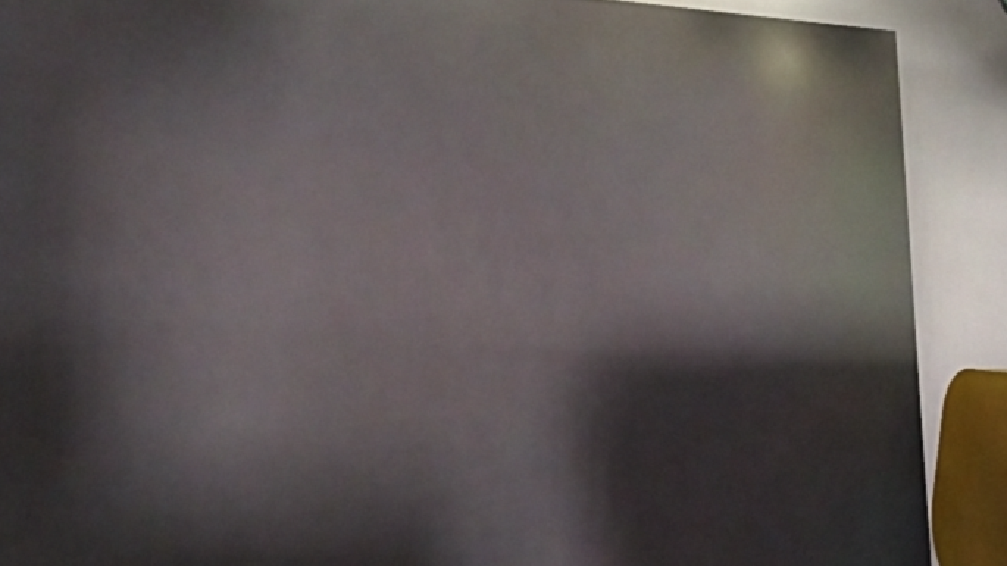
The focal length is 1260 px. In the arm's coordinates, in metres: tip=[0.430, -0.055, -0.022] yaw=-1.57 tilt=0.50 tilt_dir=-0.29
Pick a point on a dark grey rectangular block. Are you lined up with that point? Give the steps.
Dark grey rectangular block: at (112, 278)
Going straight down, the gripper lands at: (268, 448)
Offset right in the picture ≈ -0.012 m
Offset up in the picture ≈ 0.013 m
Picture right, in the arm's axes = (cos(yaw), sin(yaw)) = (cos(-1.57), sin(-1.57)) = (0.001, -1.000)
Picture up, in the arm's axes = (-sin(yaw), cos(yaw)) = (1.000, 0.001)
Move = offset right · picture right + offset up · picture up = -0.012 · (0.001, -1.000) + 0.013 · (1.000, 0.001) = (0.013, 0.012) m
Target = tip + move = (0.430, -0.055) + (0.013, 0.012) = (0.443, -0.043) m
Length of the move = √(0.013² + 0.012²) = 0.018 m
Lined up (within 0.02 m)? 0.018 < 0.02, so yes
